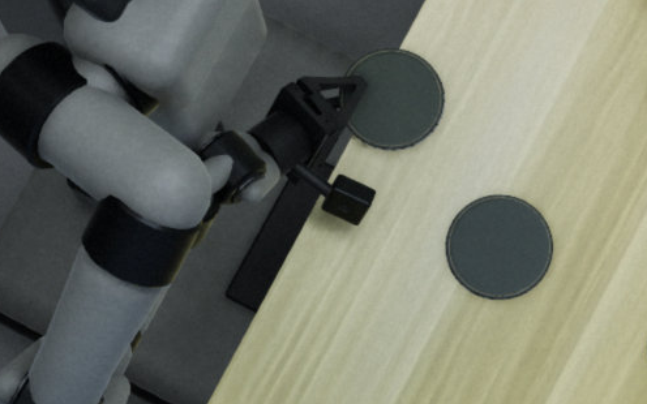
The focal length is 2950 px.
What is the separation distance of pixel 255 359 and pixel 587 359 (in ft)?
1.078

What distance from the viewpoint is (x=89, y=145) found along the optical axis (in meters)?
2.487

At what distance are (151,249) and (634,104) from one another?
26.85 inches

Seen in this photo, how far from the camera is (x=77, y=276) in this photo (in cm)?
251.4

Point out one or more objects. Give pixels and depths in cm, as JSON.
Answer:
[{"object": "black coaster", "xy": [398, 115], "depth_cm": 296.8}]

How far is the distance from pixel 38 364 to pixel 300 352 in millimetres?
416

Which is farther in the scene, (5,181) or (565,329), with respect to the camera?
(5,181)

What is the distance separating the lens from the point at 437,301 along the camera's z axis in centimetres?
293.1

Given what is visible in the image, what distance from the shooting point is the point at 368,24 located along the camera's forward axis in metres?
3.767

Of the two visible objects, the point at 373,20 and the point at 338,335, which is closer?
the point at 338,335

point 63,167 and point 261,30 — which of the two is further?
point 261,30

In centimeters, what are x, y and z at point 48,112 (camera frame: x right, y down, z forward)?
(-23.3, -7.6, 250.7)

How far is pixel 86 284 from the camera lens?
8.221ft

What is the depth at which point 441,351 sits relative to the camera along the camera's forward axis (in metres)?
2.920

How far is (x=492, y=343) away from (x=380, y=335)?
0.365 ft

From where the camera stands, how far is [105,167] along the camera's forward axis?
2478 millimetres

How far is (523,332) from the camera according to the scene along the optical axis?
114.92 inches

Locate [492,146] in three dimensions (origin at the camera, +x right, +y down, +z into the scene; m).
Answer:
(0.169, -0.056, 2.962)
